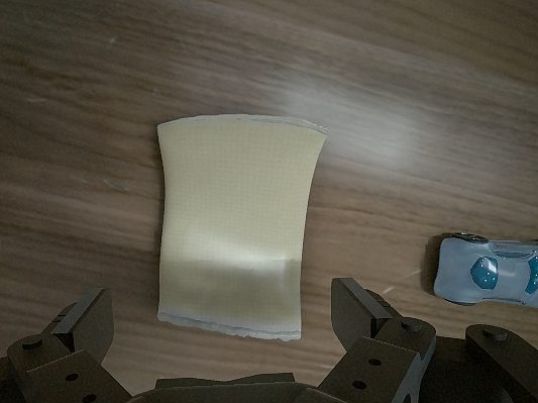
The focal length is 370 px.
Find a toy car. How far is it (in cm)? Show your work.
Pixel: (495, 263)
Edges: (490, 300), (493, 239)
Apparent span = √((493 - 490)² + (300 - 239)²) = 61 px
Actual span ≈ 3.0 cm
Distance = focal length · actual span / apparent span = 370 · 3.0 / 61 = 18.2 cm
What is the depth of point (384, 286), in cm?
19.6
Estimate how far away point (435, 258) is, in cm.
19.4
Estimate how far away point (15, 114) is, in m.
0.179
